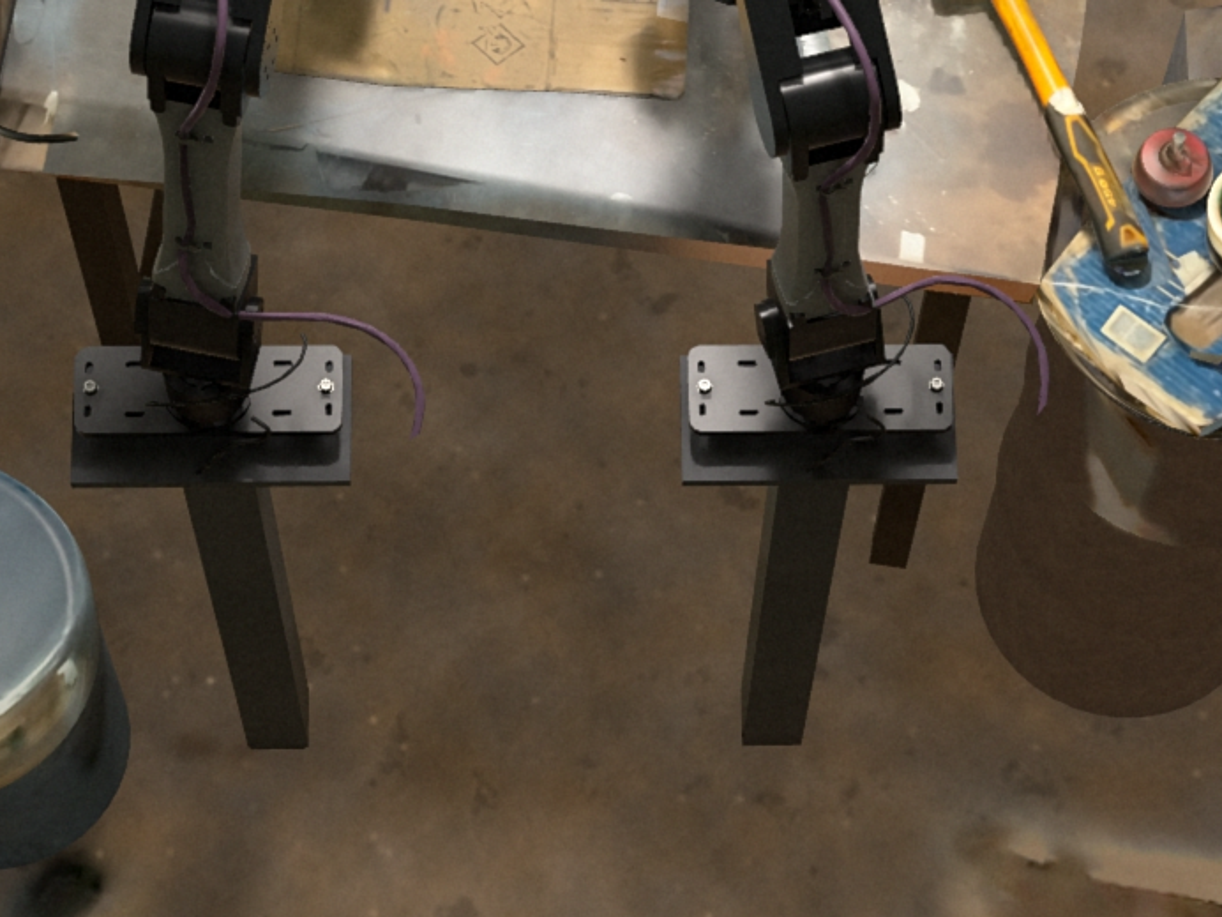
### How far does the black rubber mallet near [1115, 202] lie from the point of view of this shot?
Approximately 3.13 meters.

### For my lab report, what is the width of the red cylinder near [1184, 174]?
Approximately 0.06 meters.

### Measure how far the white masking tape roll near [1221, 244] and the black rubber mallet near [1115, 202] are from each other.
Approximately 0.09 meters.

